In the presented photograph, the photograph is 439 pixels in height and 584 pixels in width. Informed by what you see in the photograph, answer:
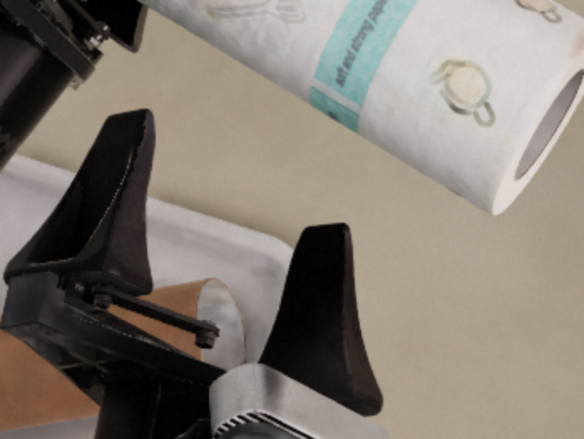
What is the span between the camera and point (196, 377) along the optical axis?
141.8 cm

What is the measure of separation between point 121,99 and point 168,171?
46 millimetres

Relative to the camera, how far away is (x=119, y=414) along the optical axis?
142.7 cm

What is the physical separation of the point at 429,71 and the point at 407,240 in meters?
0.257

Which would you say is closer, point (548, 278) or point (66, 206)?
point (66, 206)

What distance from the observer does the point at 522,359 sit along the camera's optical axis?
5.632 feet

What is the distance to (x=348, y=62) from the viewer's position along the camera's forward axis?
152.2 cm

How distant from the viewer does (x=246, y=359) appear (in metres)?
1.771

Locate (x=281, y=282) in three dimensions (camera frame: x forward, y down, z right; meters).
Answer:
(1.771, 0.027, -0.004)

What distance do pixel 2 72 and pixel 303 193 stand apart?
0.272m

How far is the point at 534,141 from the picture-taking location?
1.565 metres

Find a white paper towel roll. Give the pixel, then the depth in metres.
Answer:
[345,2], 1.519 metres

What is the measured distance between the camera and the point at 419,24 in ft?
4.967

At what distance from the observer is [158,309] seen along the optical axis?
1.409m

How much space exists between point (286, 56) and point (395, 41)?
0.045 metres

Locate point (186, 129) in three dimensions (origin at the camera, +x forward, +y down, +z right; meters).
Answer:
(1.829, -0.040, -0.047)

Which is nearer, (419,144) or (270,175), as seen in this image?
(419,144)
